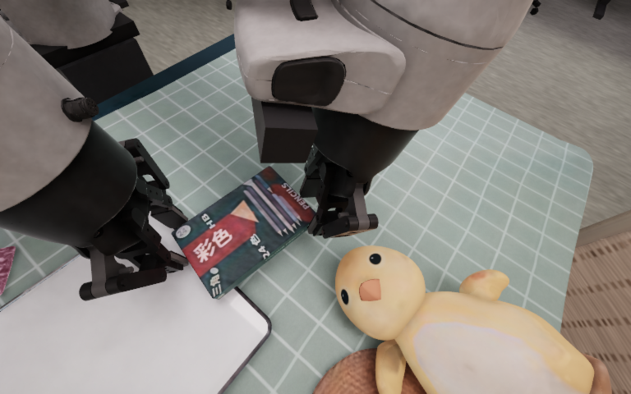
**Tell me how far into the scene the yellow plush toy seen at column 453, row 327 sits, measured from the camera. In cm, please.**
21.8

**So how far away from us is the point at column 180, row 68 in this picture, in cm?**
47.1

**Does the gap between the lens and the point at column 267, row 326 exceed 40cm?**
no

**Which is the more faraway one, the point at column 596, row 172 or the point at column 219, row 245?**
point at column 596, row 172

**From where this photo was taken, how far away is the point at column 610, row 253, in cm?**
53.0

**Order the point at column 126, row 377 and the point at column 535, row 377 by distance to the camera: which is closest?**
point at column 535, row 377

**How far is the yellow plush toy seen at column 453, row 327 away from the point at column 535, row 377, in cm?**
6.5

